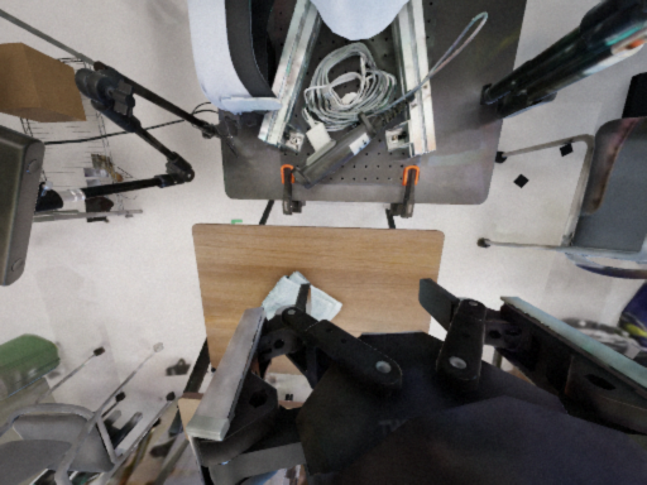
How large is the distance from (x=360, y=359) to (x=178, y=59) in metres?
1.61

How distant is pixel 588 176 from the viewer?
638mm

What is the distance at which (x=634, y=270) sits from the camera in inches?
26.72

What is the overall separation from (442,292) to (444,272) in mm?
1274

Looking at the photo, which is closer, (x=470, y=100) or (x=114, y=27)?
(x=470, y=100)

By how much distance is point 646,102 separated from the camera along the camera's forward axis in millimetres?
921

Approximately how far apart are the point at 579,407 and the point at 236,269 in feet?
1.82

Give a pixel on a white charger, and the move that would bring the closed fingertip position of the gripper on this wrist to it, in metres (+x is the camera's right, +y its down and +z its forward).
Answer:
(317, 134), offset (-0.044, -0.252, 0.222)

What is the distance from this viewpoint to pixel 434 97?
1.298 ft

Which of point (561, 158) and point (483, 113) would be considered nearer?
point (483, 113)

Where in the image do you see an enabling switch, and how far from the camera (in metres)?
(326,153), 0.382 metres

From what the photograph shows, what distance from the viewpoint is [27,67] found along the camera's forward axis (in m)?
0.83

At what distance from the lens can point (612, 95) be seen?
944 mm

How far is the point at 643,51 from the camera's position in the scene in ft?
2.95

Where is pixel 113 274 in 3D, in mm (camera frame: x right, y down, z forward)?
(-1488, 228, 1383)

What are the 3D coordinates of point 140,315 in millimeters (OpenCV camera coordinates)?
(-1350, 537, 1445)

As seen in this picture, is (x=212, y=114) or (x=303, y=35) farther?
(x=212, y=114)

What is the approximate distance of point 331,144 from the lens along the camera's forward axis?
1.239 ft

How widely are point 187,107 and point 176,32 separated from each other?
1.143ft
